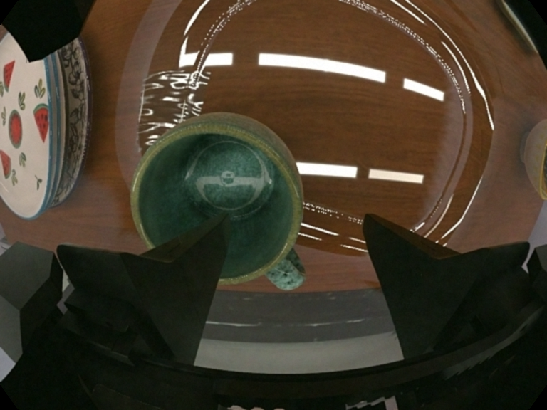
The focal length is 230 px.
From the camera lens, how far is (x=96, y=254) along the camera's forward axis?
0.127 ft

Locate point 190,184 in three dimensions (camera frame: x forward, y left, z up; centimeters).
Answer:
(17.5, 6.8, 1.7)

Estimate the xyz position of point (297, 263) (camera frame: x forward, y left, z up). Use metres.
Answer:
(0.168, -0.018, -0.045)

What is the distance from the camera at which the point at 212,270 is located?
0.287ft

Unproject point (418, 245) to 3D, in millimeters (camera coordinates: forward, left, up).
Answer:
(68, -51, -14)

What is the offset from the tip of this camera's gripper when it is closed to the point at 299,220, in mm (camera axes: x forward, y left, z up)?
(1, -1, 2)

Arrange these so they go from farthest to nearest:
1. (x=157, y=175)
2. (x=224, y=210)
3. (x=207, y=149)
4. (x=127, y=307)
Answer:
(x=224, y=210) → (x=207, y=149) → (x=157, y=175) → (x=127, y=307)

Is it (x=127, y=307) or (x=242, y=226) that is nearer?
(x=127, y=307)

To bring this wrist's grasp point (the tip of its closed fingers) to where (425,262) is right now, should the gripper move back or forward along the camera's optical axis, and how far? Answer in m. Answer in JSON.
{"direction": "back", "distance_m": 0.052}

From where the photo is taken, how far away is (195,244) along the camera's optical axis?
0.239 feet

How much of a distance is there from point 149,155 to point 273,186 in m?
0.102

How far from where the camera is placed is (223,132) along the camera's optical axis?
0.095 m

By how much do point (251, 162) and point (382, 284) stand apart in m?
0.127

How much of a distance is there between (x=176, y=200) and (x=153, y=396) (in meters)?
0.149

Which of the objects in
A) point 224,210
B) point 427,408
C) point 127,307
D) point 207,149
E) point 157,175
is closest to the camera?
point 427,408

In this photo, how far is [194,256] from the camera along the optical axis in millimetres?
72

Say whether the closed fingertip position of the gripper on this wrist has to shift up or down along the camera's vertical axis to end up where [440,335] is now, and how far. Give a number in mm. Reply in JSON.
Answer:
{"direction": "down", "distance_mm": 33}

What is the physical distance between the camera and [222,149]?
0.167m

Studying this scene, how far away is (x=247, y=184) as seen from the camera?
179mm

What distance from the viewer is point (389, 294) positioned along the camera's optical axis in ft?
0.268

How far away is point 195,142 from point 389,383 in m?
0.173

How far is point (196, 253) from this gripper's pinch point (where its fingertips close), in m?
0.056

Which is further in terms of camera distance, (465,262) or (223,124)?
(223,124)

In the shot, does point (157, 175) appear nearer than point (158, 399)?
No

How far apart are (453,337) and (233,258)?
0.445 ft

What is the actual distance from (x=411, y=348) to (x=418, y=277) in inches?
1.14

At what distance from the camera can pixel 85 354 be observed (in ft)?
0.115
